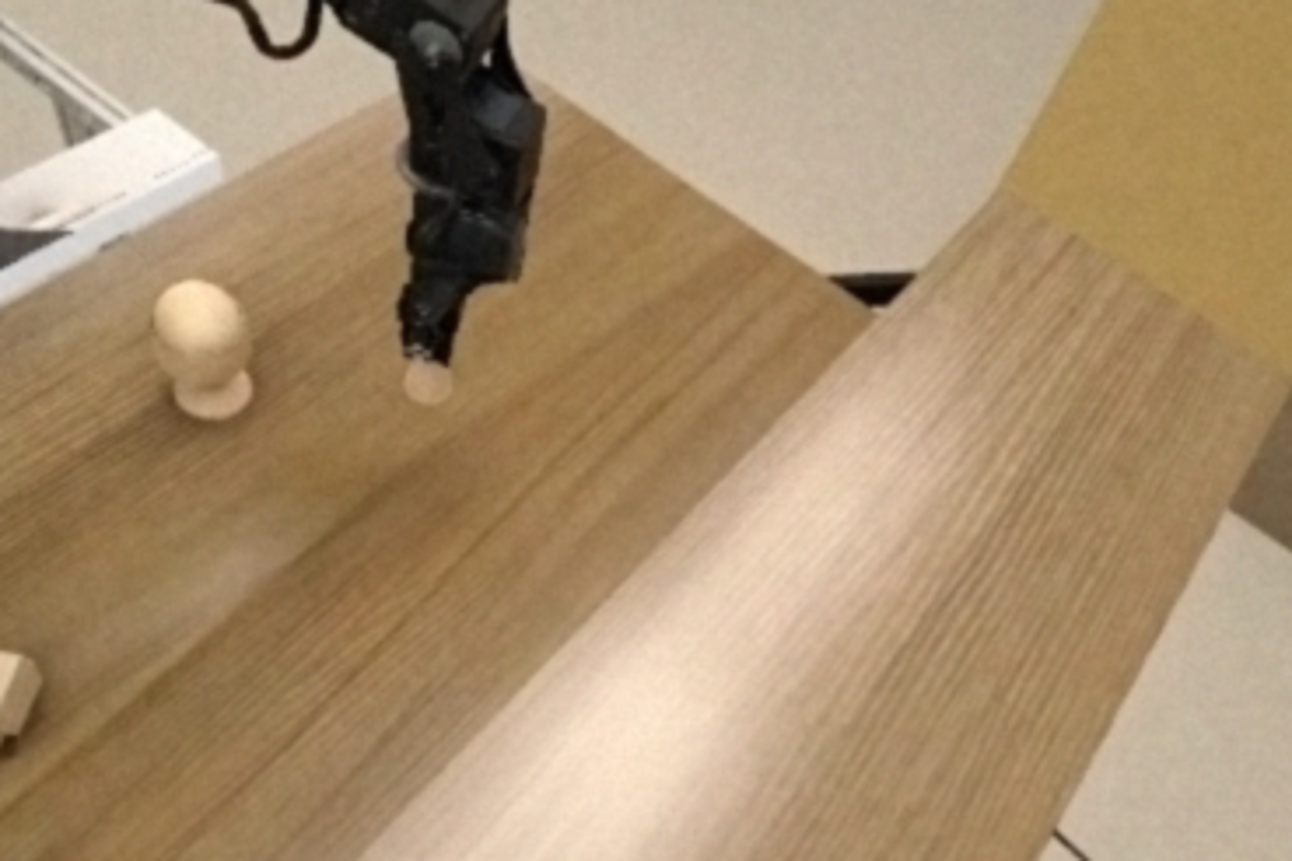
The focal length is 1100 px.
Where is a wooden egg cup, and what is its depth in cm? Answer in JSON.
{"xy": [204, 383], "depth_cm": 57.9}
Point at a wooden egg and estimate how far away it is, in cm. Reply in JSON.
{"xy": [208, 323], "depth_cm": 55.6}
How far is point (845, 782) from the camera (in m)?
0.434
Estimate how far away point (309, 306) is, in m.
0.667
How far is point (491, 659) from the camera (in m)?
0.574
